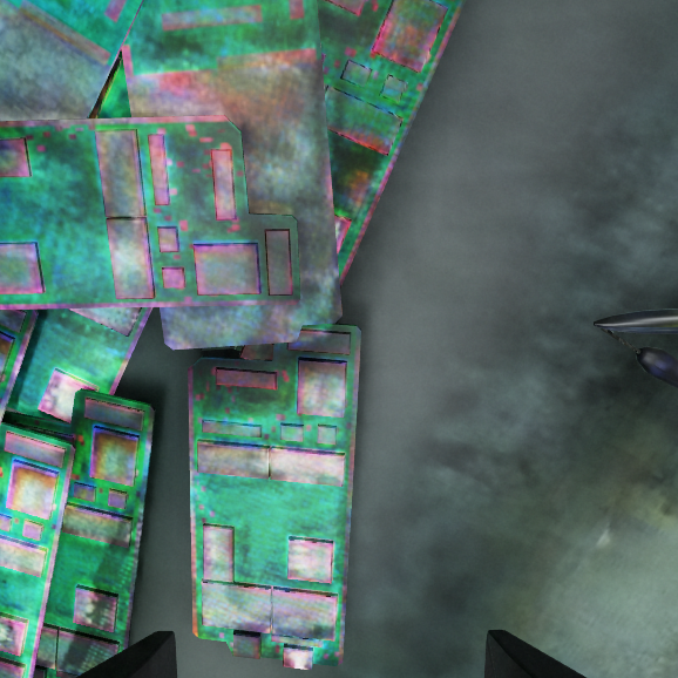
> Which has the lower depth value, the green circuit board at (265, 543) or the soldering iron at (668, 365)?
soldering iron
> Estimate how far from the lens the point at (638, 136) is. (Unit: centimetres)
16.7
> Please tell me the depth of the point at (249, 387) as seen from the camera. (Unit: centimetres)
18.5
